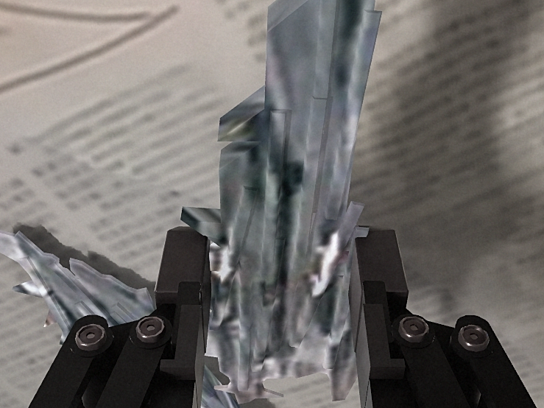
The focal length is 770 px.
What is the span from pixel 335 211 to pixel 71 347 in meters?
0.052

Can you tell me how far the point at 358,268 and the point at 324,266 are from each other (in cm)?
1.4

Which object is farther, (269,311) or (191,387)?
(269,311)

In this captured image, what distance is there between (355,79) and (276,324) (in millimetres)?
66

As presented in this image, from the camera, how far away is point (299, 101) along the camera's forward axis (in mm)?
125

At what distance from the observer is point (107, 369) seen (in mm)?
129

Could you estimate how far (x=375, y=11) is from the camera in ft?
0.374

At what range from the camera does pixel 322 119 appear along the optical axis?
127 millimetres

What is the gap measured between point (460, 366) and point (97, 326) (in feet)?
0.199

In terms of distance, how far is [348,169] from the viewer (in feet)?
0.447

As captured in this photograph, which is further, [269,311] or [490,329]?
[269,311]

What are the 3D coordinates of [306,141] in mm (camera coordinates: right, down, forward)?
(6, -11, 131)

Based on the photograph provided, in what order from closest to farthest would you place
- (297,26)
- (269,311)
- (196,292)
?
(297,26)
(196,292)
(269,311)

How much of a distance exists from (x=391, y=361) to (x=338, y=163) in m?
0.035

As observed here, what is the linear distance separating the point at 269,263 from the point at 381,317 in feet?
0.096

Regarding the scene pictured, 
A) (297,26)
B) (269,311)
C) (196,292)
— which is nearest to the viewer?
(297,26)

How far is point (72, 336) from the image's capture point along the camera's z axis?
0.422 ft

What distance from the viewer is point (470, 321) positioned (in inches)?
5.18

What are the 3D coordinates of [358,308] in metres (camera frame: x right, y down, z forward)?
(0.016, 0.019, 0.142)

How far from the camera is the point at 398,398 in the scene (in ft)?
0.403

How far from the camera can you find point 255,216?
5.70 inches

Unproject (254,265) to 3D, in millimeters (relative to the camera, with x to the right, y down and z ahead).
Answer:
(-4, 12, 155)

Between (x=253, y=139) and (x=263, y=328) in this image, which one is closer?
(x=253, y=139)
